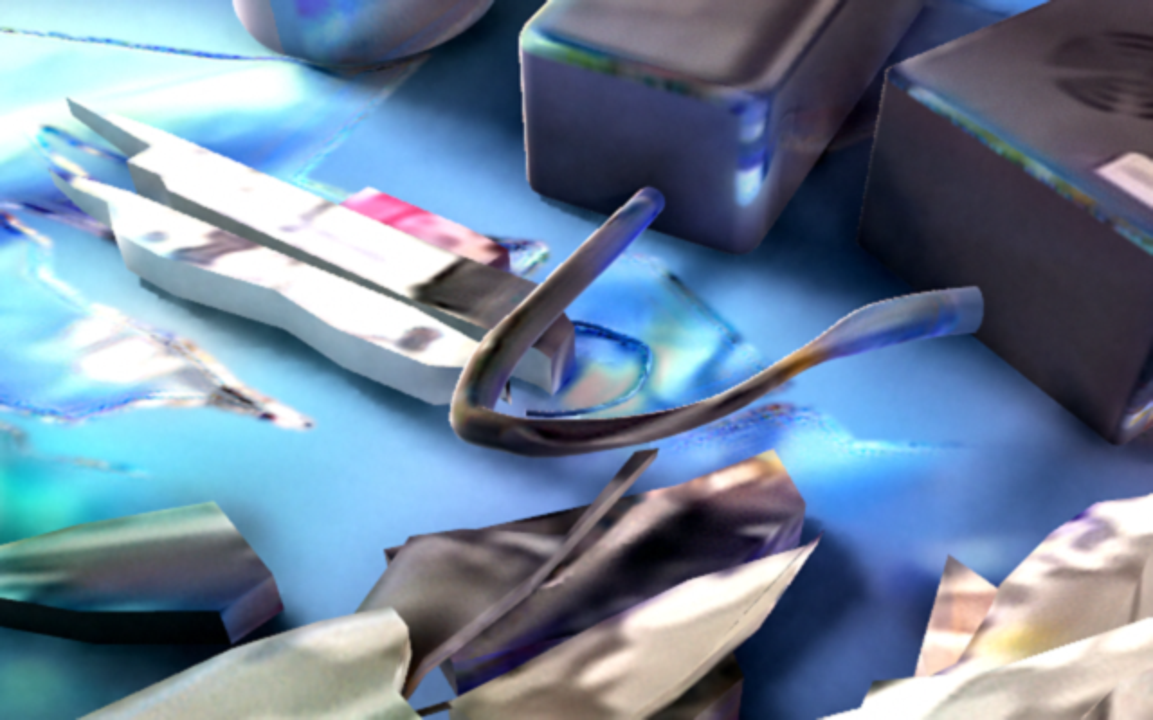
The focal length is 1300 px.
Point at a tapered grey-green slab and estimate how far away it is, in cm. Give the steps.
Pixel: (63, 580)
Endpoints: (142, 513), (142, 643)
Apparent size = 643 - 513 = 130 px
Physical size ~ 2.2 cm
Distance = focal length * physical size / apparent size = 1300 * 2.2 / 130 = 22.0 cm
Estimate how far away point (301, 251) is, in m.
0.271
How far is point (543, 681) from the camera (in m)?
0.182
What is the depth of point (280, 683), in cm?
17.7
